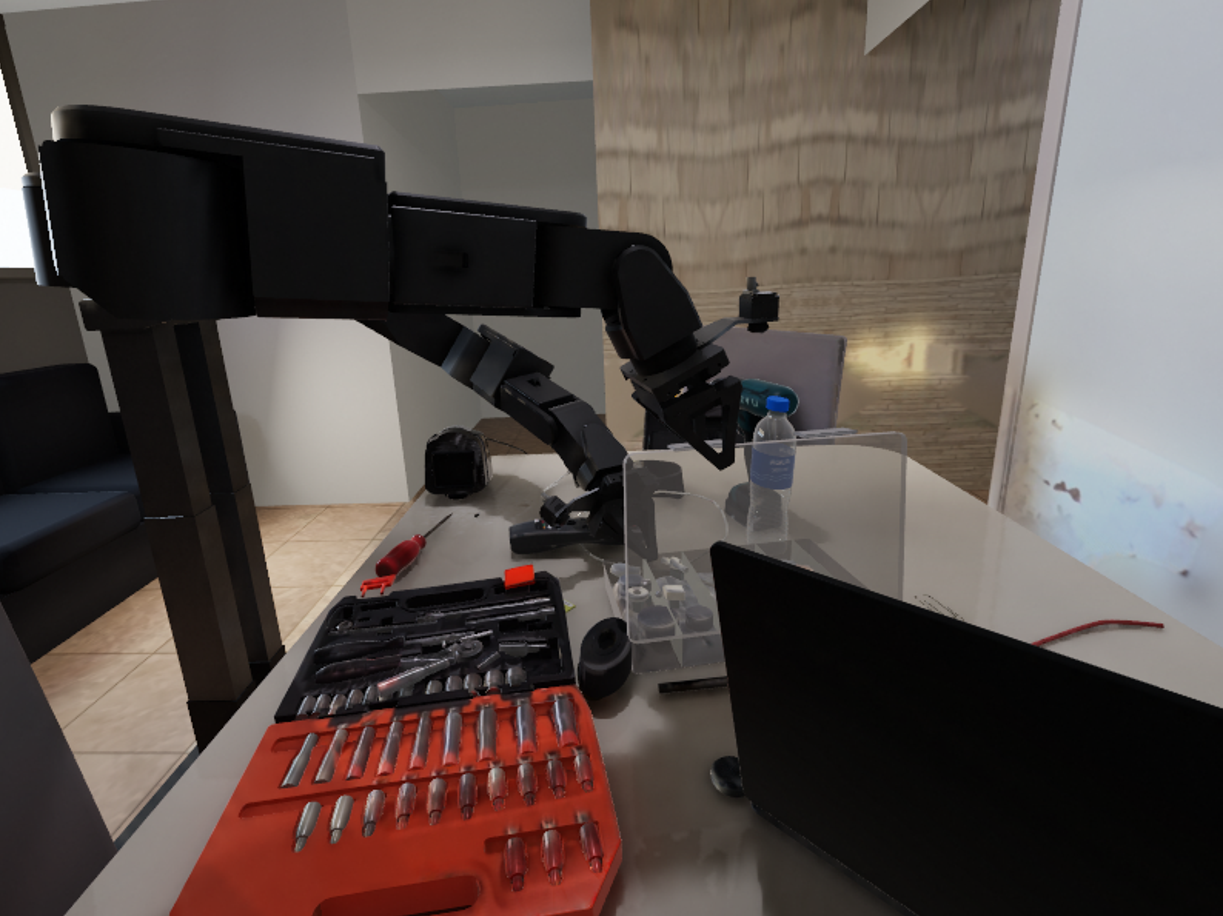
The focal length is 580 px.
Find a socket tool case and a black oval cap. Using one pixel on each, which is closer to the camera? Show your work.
Socket tool case: at (469, 772), depth ≈ 42.6 cm
Black oval cap: at (596, 679), depth ≈ 50.8 cm
Compare the depths: 42.6 < 50.8
Closer to the camera: socket tool case
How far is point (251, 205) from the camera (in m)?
0.324
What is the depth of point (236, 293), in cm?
34.3
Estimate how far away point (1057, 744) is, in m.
0.228
